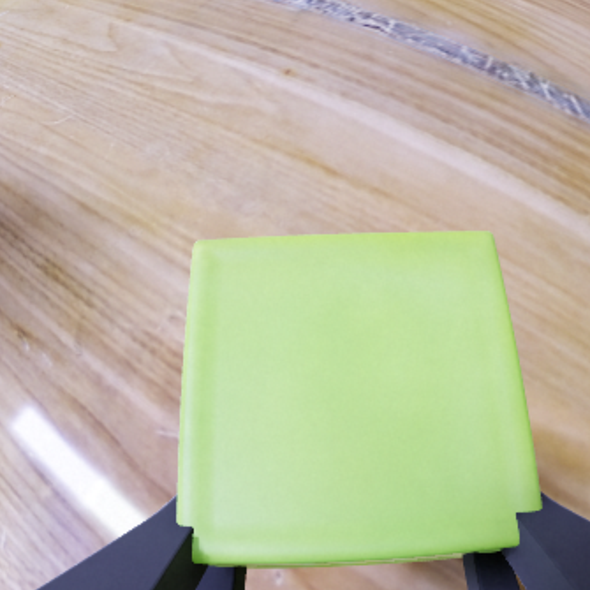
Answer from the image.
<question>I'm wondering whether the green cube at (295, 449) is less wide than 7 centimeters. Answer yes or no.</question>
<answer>yes</answer>
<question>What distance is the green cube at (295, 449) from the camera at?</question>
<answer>About 8.0 centimeters from the camera.</answer>
